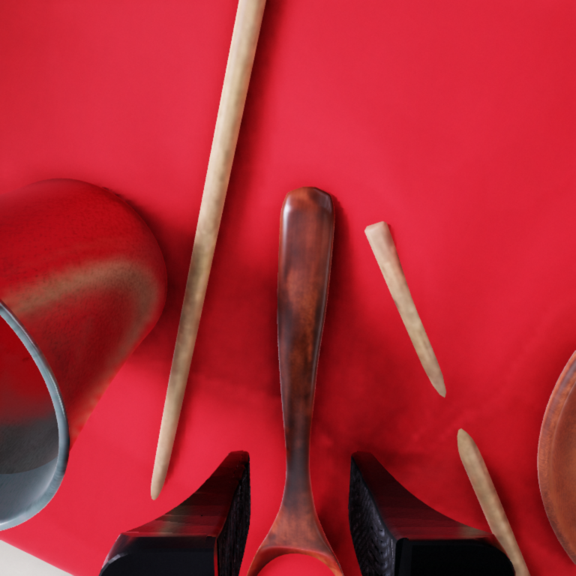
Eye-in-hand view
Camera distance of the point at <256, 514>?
That's 22.0 centimetres.
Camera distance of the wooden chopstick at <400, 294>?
That's 16.9 centimetres.
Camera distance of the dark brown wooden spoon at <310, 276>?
That's 16.9 centimetres.
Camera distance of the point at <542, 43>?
That's 14.1 centimetres.
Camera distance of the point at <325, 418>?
That's 19.7 centimetres.
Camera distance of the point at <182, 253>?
That's 18.5 centimetres.
